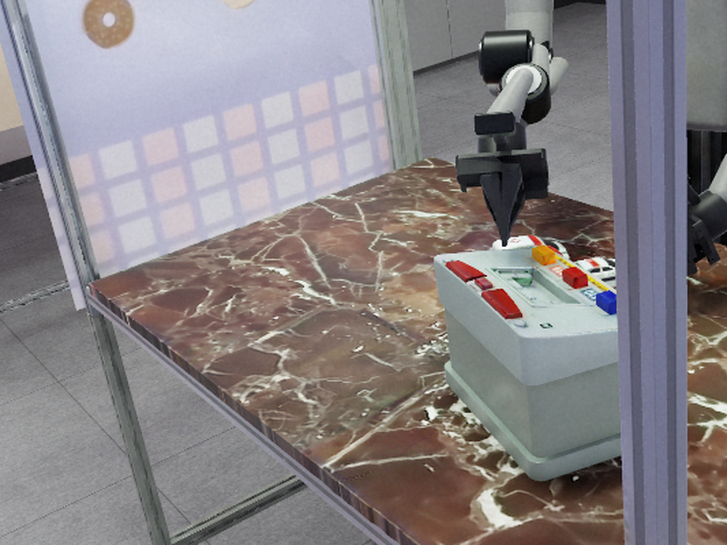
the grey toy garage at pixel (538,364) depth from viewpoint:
100.1 centimetres
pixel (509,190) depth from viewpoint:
115.7 centimetres
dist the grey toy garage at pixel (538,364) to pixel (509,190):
23.8 centimetres
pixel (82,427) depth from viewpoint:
272.2 centimetres
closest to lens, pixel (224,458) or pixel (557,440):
Pixel (557,440)
